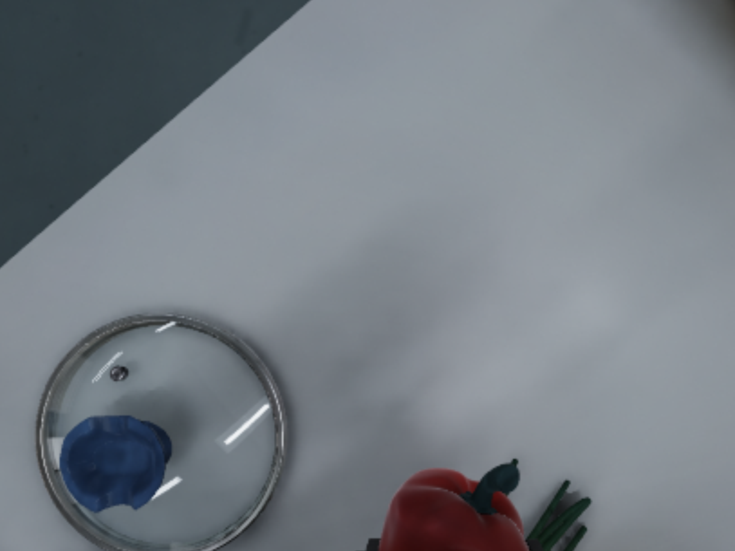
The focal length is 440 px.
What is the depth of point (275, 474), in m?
0.299
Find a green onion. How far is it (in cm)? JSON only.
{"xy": [557, 528], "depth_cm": 29.7}
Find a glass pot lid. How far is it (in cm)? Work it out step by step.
Location: (181, 457)
Edges: (34, 438), (287, 438)
Apparent size = 287 - 34 = 253 px
Actual size ~ 17.4 cm
Distance from the camera = focal length * actual size / apparent size = 440 * 17.4 / 253 = 30.3 cm
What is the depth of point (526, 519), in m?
0.308
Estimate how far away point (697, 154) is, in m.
0.305
